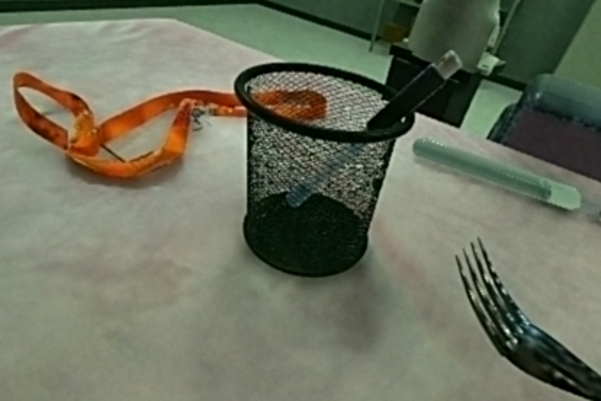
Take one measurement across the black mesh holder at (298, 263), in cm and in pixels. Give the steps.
Real span ~ 12.7 cm
Edges: (324, 65), (324, 277)
Span in the image = 277 - 65 = 212 px
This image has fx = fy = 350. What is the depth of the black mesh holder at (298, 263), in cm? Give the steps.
Depth = focal length * real span / span in the image = 350 * 12.7 / 212 = 21.0 cm
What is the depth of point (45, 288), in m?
0.171
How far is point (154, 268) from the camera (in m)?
0.192
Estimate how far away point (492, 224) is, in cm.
28.5
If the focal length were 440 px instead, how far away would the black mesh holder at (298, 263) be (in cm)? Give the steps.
Depth = focal length * real span / span in the image = 440 * 12.7 / 212 = 26.4 cm
